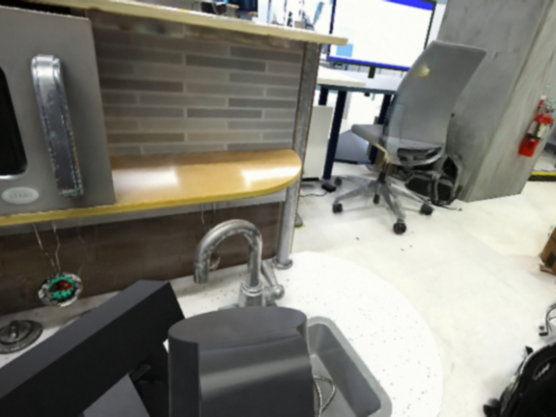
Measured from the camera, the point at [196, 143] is 49.2 cm away.
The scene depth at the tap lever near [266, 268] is 57.4 cm.
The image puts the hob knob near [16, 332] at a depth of 48.3 cm.
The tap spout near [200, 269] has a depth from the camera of 43.2 cm.
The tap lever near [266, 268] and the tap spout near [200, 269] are 16.4 cm apart.
